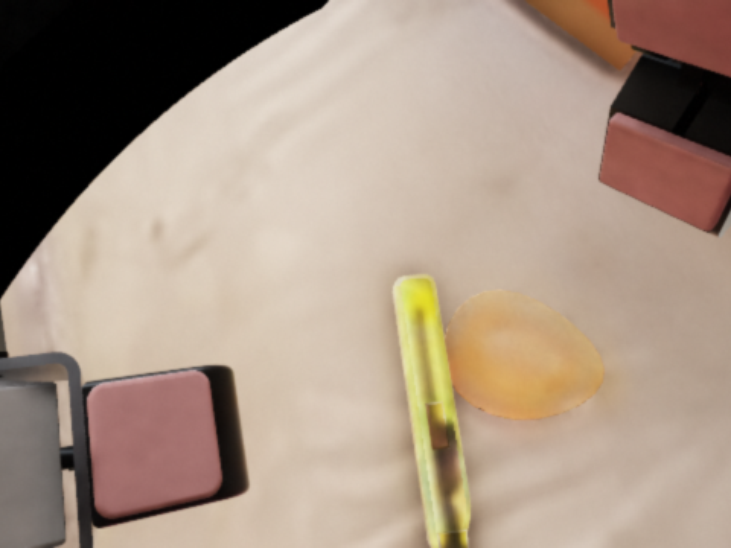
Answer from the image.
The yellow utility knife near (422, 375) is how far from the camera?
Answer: ~19.8 centimeters.
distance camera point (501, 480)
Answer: ~20.0 centimeters.
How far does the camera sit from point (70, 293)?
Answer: ~20.9 centimeters.
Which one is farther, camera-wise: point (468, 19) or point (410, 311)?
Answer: Point (468, 19).
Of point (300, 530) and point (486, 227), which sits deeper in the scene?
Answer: Point (486, 227).
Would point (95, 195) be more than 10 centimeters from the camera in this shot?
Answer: Yes.
